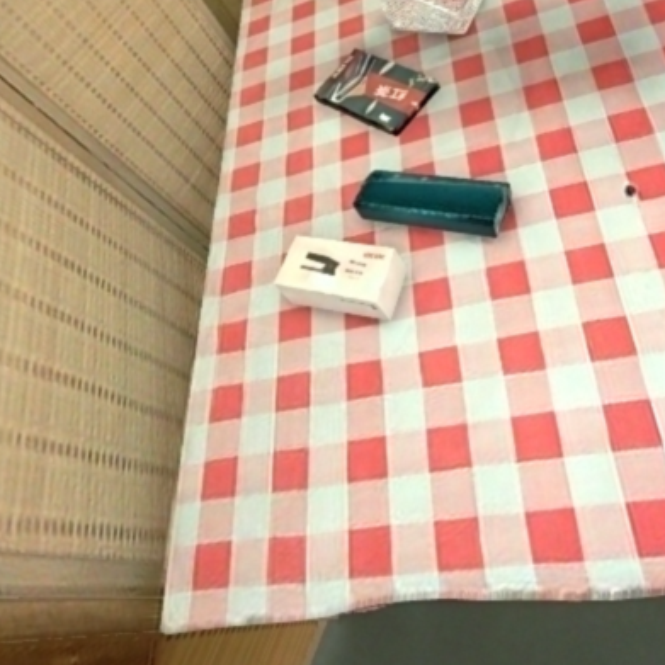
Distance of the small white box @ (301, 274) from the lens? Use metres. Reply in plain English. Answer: Looks like 0.606 metres.
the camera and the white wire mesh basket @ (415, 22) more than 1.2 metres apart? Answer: no
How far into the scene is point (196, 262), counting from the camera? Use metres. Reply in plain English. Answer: Depth: 0.960 metres.
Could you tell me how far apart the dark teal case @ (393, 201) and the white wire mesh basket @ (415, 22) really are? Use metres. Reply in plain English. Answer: roughly 0.337 metres
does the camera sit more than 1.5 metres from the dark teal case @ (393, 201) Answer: no
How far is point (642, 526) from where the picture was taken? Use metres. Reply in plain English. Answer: The depth is 0.432 metres.
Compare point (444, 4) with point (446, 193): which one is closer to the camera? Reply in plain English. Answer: Pretty sure it's point (446, 193).
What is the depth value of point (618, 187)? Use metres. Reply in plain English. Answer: Estimated at 0.538 metres.
